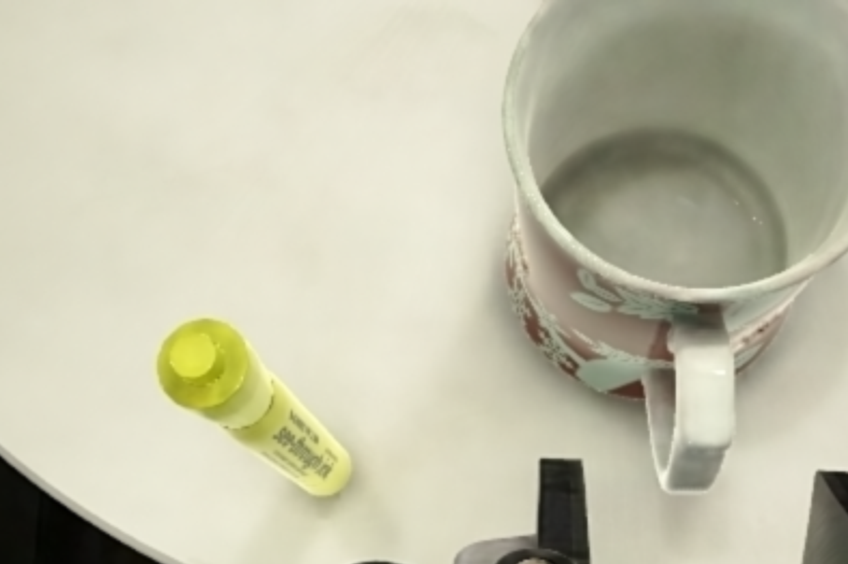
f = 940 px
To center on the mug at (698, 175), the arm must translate right.
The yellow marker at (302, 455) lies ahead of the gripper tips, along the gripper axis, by 6 cm.
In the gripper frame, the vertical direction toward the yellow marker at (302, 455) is down.
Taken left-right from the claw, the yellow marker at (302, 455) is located 9 cm left.
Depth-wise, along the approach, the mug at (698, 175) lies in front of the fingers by 16 cm.
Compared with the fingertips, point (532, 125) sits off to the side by 3 cm left.
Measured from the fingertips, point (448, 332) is 15 cm away.
